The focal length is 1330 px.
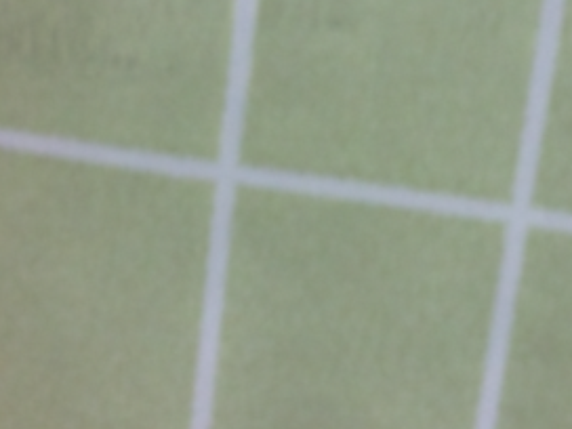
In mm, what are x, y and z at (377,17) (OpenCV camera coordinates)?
(12, -25, 171)

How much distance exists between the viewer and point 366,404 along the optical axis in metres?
0.19

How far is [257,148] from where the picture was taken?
0.18 m

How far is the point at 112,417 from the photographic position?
0.19 metres

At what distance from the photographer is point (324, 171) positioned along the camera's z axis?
0.18 m

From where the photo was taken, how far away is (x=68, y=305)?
0.19m

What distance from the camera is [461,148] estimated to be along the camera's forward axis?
0.571 ft

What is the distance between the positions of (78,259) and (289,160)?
33mm

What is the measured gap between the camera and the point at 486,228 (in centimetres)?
17.6

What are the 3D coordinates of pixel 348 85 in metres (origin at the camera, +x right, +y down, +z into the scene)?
(0.008, -0.017, 0.175)

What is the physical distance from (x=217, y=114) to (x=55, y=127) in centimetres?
2.3

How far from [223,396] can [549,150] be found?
57mm

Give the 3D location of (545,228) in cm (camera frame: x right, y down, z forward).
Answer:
(3.4, 0.2, 17.5)

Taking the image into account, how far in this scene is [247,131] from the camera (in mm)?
178

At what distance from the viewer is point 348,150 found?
176 mm

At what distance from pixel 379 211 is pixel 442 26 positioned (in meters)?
0.03
